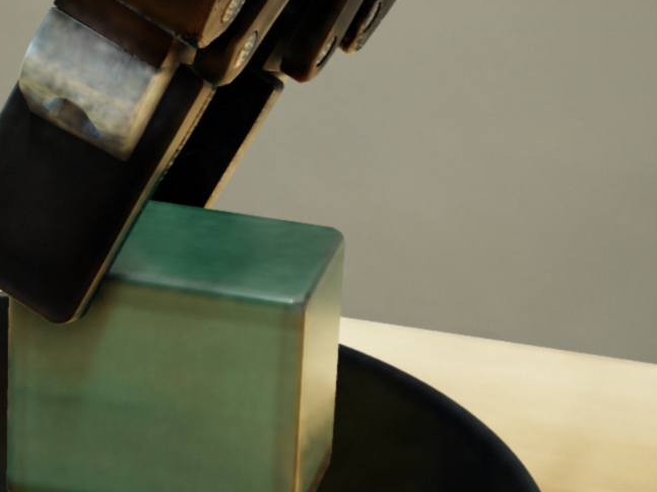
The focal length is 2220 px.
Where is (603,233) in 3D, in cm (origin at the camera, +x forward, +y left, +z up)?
(87.0, -10.7, 0.5)

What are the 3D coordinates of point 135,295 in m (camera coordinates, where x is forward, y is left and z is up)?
(0.292, 0.025, -0.007)

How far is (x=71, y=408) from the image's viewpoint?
0.300 m

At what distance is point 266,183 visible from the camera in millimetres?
906

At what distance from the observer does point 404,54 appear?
87.1 cm

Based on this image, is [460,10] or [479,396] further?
[460,10]

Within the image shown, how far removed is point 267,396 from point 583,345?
1.985 ft

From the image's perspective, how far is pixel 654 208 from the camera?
0.861 m

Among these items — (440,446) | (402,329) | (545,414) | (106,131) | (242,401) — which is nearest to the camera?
(106,131)

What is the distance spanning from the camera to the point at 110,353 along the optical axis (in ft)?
0.970

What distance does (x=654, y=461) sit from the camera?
0.521 m

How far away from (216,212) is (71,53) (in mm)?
50

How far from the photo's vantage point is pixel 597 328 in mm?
884

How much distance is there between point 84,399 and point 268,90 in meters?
0.052

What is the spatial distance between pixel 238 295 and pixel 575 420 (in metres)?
0.262

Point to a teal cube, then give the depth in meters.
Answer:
(162,425), 0.298 meters

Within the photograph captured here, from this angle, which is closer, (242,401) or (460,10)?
(242,401)

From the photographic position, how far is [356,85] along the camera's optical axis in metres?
0.881
